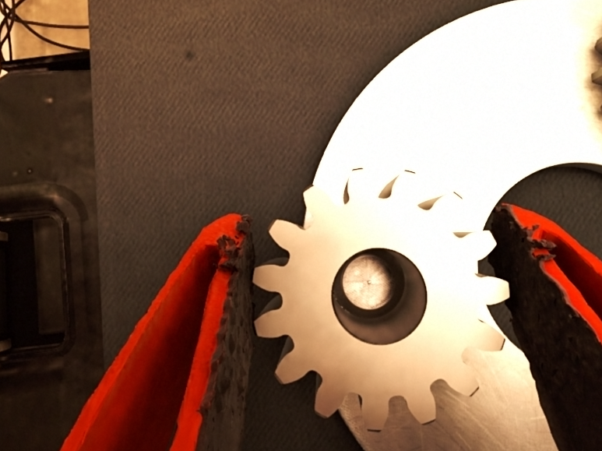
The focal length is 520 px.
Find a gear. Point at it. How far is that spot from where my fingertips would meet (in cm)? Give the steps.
Where the fingertips would meet: pixel (369, 252), depth ≈ 10.0 cm
Gear: pixel (423, 250), depth ≈ 8.5 cm
Ahead = object depth − fingertip depth = 8.5 − 10.0 = -1.5 cm
Right of the fingertips ≈ 0.7 cm
Down from the fingertips ≈ -0.3 cm
Straight-line distance = √(ahead² + right² + down²) = √((-1.5)² + 0.7² + (-0.3)²) = 1.7 cm
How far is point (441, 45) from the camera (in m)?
0.132
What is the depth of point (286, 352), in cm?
8.6
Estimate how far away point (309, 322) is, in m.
0.084
